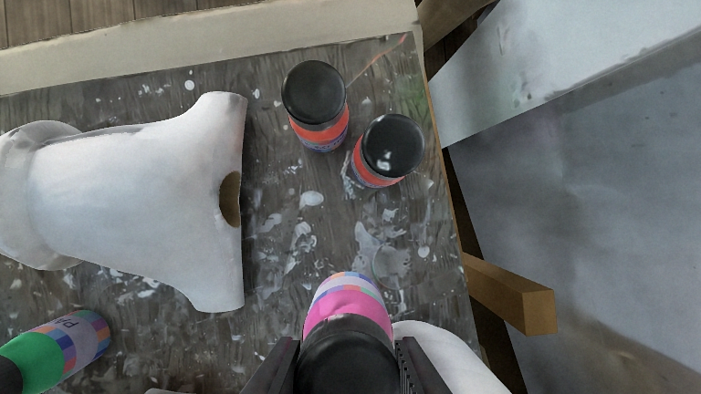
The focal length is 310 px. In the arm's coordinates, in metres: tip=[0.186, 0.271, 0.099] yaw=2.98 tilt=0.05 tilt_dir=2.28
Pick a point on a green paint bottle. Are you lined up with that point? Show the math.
Green paint bottle: pixel (59, 358)
Spot straight below the gripper: (346, 357)
Gap right in the picture: about -0.180 m
Gap up in the picture: about -0.041 m
Picture right, in the arm's axes = (cos(yaw), sin(yaw)) = (cos(2.98), sin(2.98)) = (-0.987, 0.161)
Picture up, in the arm's axes = (-sin(yaw), cos(yaw)) = (-0.161, -0.987)
Move = gap right * picture right + gap up * picture up = -0.180 * (-0.987, 0.161) + (-0.041) * (-0.161, -0.987) = (0.184, 0.011) m
Goal = tip + move = (0.186, 0.271) + (0.184, 0.011) = (0.370, 0.282) m
Distance to move = sqrt(0.184^2 + 0.011^2) = 0.184 m
Lined up (within 0.02 m)? 0.184 >= 0.02, so no
